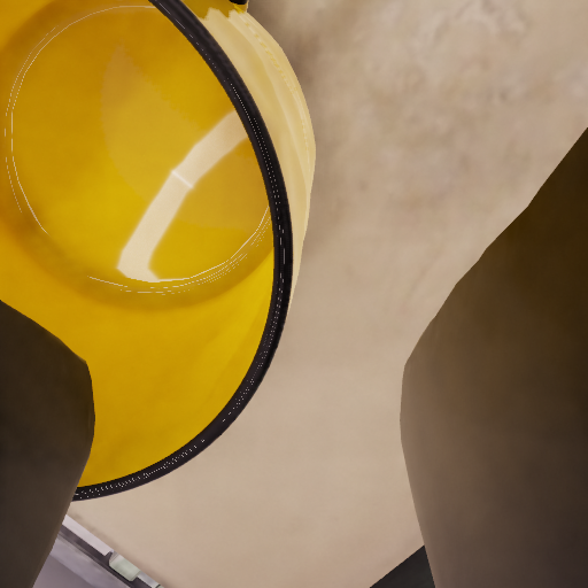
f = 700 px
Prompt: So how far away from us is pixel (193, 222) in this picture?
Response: 7.0 in

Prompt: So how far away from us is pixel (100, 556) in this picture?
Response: 10.7 in

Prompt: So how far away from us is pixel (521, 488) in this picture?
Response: 1.7 in

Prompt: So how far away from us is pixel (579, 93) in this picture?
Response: 6.6 in

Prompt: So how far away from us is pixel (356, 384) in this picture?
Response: 7.9 in

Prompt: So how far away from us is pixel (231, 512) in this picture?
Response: 8.6 in

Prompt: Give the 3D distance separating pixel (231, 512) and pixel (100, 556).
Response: 3.2 in

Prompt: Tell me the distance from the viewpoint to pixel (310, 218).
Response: 7.2 in

